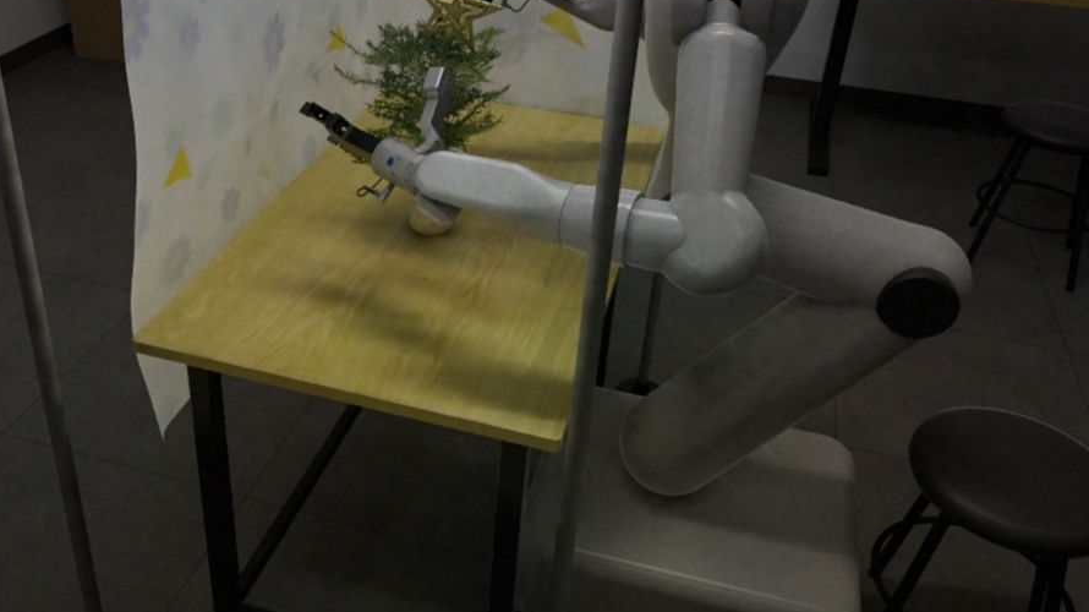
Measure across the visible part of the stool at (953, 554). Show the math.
Physical size ≈ 33.3 cm
Endpoints: (876, 539), (1065, 576)
Size in the image = √((1065 − 876)² + (576 − 539)²) = 193 px
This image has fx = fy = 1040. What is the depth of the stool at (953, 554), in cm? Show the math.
Depth = focal length × physical size / size in the image = 1040 × 33.3 / 193 = 179.4 cm
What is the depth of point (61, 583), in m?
1.965
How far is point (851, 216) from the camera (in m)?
1.529
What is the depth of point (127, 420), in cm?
237.6
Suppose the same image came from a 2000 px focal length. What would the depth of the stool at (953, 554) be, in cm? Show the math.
Depth = focal length × physical size / size in the image = 2000 × 33.3 / 193 = 345.1 cm
